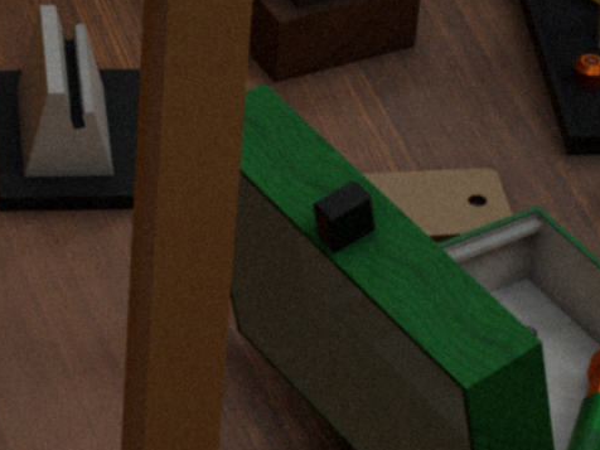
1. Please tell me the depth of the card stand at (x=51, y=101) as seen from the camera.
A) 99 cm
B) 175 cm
B
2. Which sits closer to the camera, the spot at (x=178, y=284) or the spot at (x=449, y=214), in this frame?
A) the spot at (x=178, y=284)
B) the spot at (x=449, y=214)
A
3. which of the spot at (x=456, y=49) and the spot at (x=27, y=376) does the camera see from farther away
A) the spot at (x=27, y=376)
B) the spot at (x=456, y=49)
B
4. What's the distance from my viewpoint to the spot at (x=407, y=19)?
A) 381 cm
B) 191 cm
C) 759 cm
B
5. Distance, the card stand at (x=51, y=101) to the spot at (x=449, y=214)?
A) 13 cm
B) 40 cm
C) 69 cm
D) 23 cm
D
